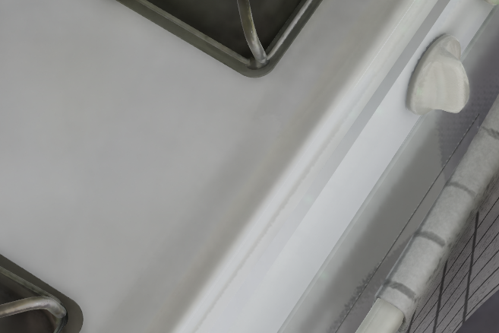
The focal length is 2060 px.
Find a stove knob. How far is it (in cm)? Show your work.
Position in the image: (441, 88)
Endpoints: (412, 76), (465, 72)
Apparent span = sqrt((465 - 412)^2 + (76 - 72)^2) = 53 px
Actual span ≈ 3.3 cm
Distance = focal length * actual span / apparent span = 2060 * 3.3 / 53 = 128.3 cm
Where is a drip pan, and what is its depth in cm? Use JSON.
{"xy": [7, 264], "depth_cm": 118.7}
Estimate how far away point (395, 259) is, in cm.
151.3
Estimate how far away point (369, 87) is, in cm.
124.1
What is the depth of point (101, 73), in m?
1.236
